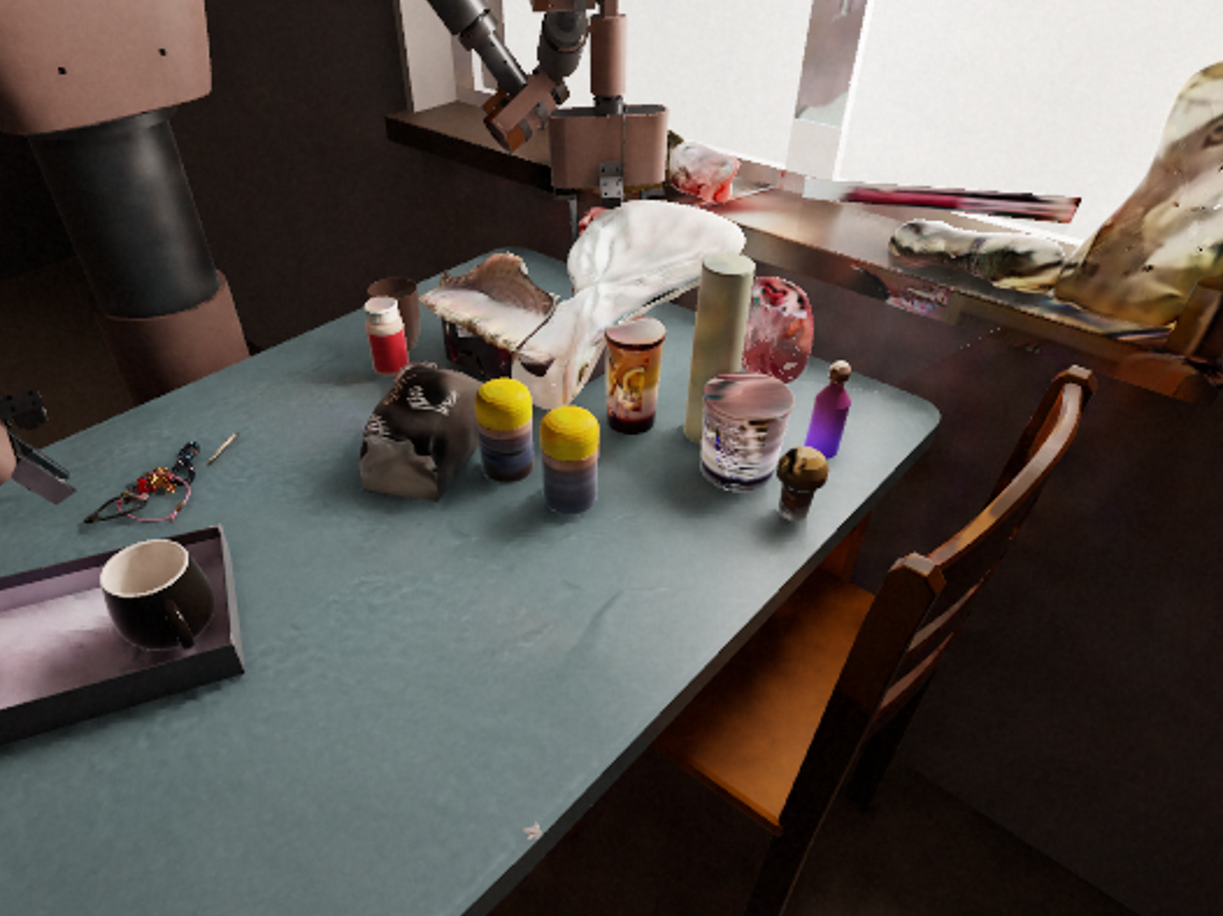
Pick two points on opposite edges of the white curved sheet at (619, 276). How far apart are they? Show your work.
Real size ~ 29.9 cm
Edges: (511, 373), (695, 209)
Size in the image = sqrt((695 - 511)**2 + (373 - 209)**2) = 246 px
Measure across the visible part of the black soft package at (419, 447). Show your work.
Real size ~ 15.0 cm
Edges: (412, 497), (431, 367)
Size in the image = sqrt((431 - 412)**2 + (497 - 367)**2) = 131 px
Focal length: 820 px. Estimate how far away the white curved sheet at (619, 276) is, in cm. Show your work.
Distance from the camera = focal length * real size / size in the image = 820 * 29.9 / 246 = 99.7 cm
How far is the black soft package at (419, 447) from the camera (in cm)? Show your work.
Distance from the camera = focal length * real size / size in the image = 820 * 15.0 / 131 = 93.9 cm
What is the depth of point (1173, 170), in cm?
81.2
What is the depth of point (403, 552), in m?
0.846
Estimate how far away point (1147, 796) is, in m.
1.179
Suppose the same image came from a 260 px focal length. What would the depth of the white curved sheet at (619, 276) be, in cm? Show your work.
Distance from the camera = focal length * real size / size in the image = 260 * 29.9 / 246 = 31.6 cm
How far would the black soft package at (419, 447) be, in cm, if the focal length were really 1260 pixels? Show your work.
Distance from the camera = focal length * real size / size in the image = 1260 * 15.0 / 131 = 144.3 cm
